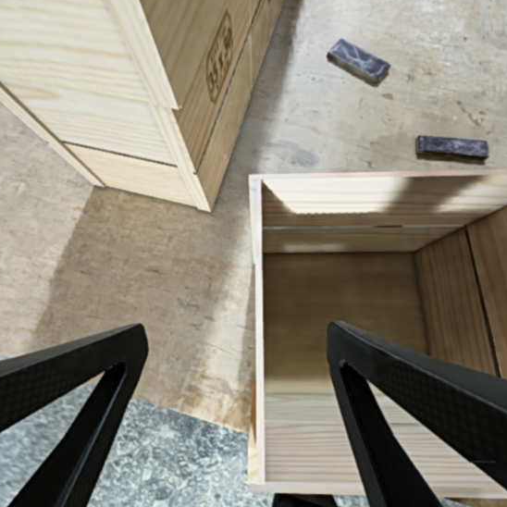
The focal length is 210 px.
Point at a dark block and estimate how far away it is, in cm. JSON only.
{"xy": [362, 57], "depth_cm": 54.2}
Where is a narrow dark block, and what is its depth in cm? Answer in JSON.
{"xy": [431, 145], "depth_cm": 48.1}
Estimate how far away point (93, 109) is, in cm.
29.5
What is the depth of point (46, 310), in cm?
44.2
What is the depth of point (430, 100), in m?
0.522
